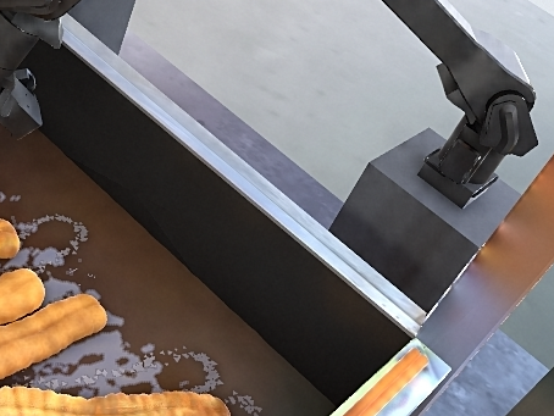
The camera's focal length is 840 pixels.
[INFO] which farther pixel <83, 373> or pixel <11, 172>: Pixel <11, 172>
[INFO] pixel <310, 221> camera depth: 82 cm
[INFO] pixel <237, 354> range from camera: 85 cm
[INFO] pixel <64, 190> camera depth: 93 cm
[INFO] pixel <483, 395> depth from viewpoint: 212 cm
